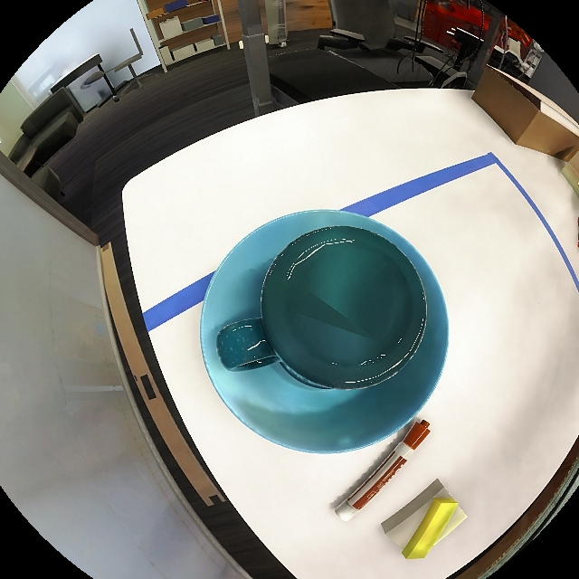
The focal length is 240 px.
The front-to-back separation from the dark green mug seen at (342, 318) back to the red brown marker seen at (398, 455) is 0.041 m.
Seen from the camera, of the spot at (401, 317) and the cardboard box seen at (496, 110) the further one is the cardboard box seen at (496, 110).
Seen from the camera, the spot at (422, 199) lies further off than the spot at (293, 546) by about 0.114 m.
The spot at (245, 377) lies at roughly 0.175 m from the camera.
Along the camera's viewing axis, the spot at (463, 488) is 0.150 m out.
The depth at the spot at (509, 186) is 0.270 m.
